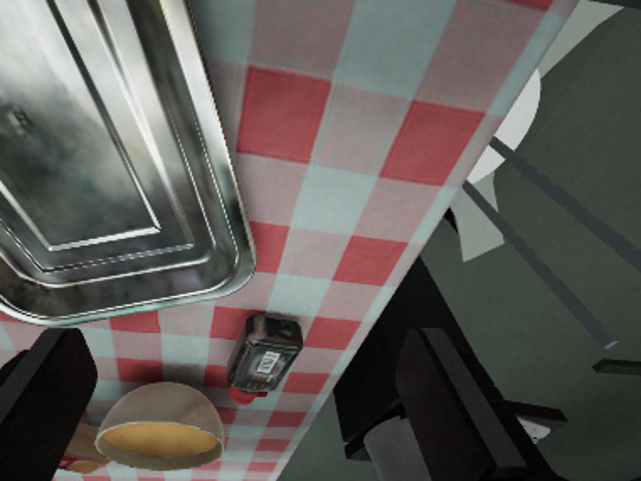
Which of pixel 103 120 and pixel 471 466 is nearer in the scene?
pixel 471 466

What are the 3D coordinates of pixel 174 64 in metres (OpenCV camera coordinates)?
(-0.063, -0.070, 0.148)

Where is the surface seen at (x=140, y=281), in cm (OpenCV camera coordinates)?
(-12.6, 3.0, 21.8)

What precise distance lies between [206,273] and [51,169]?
0.103m

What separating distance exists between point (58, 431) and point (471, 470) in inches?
3.42

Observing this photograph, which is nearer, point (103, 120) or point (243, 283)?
point (103, 120)

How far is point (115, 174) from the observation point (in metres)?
0.179

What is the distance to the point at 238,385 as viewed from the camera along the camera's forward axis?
274mm

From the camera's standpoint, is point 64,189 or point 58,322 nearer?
point 64,189

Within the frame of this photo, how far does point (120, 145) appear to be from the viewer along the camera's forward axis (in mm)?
171

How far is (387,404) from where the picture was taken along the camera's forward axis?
1.296 feet

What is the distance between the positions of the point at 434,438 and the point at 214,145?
0.489ft

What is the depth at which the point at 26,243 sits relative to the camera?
18.9 cm

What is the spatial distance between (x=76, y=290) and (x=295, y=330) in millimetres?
161

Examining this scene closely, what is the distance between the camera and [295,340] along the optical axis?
0.255 meters

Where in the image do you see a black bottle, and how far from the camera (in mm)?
[275, 352], 252 mm

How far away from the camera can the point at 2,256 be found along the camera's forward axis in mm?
190

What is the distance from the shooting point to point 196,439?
0.297 m
